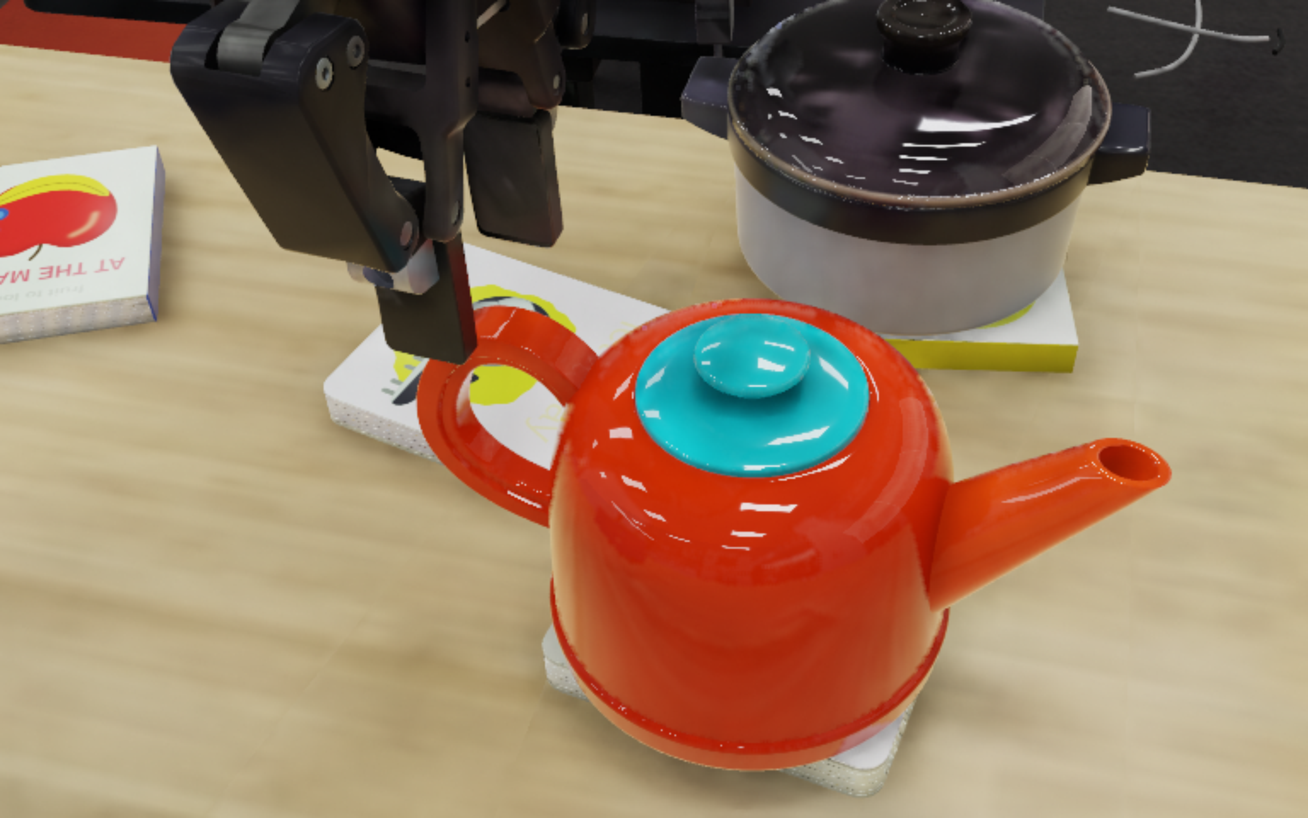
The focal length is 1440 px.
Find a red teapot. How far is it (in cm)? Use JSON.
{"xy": [717, 599], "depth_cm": 32.5}
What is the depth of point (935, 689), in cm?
40.1
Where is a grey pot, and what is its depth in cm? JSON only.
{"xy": [884, 292], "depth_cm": 47.4}
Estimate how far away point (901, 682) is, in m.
0.36
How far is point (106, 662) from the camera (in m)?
0.42
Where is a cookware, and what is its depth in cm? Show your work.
Position in the image: (867, 97)
Edges: (727, 104), (1112, 104)
Apparent span = 1112 − 727 = 385 px
Physical span ≈ 12.6 cm
Distance = focal length × physical span / apparent span = 1440 × 12.6 / 385 = 47.1 cm
